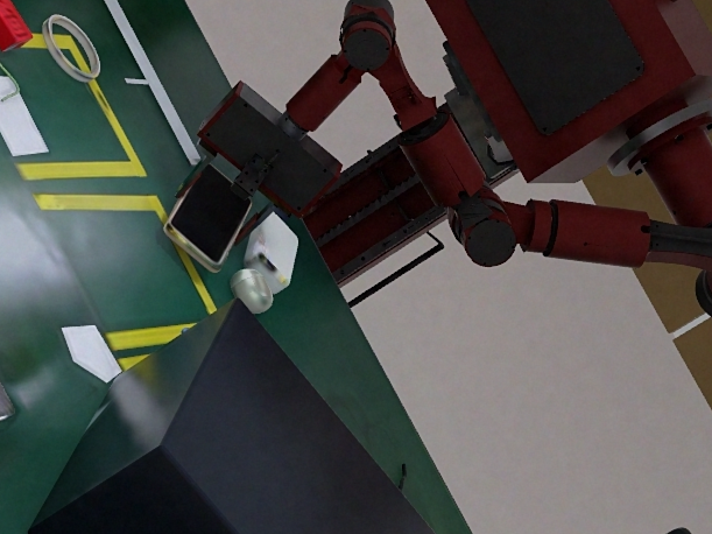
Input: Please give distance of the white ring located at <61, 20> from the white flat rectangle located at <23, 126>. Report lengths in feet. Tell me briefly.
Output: Looks like 0.8 feet.
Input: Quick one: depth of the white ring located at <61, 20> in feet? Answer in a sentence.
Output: That's 10.0 feet.
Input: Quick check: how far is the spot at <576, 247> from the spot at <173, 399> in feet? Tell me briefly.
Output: Close to 2.7 feet.
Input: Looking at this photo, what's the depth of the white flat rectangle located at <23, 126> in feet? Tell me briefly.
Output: Close to 9.3 feet.
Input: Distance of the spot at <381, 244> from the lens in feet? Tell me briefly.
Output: Estimated at 12.0 feet.
